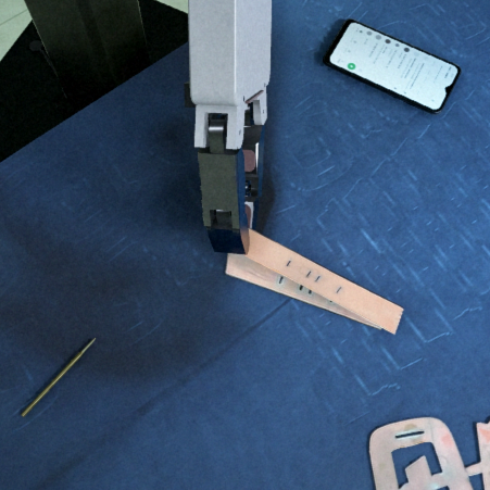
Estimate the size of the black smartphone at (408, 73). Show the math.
Actual size ≈ 15.7 cm
Edges: (333, 39), (450, 92)
Size in pixels = √((450 − 333)² + (92 − 39)²) = 128 px
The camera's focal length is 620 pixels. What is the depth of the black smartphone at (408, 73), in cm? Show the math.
Depth = focal length × actual size ÷ size in pixels = 620 × 15.7 ÷ 128 = 76.0 cm
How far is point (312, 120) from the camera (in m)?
0.738
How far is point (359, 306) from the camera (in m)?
0.625
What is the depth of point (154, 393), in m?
0.622
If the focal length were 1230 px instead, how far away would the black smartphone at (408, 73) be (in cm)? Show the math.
Depth = focal length × actual size ÷ size in pixels = 1230 × 15.7 ÷ 128 = 150.9 cm
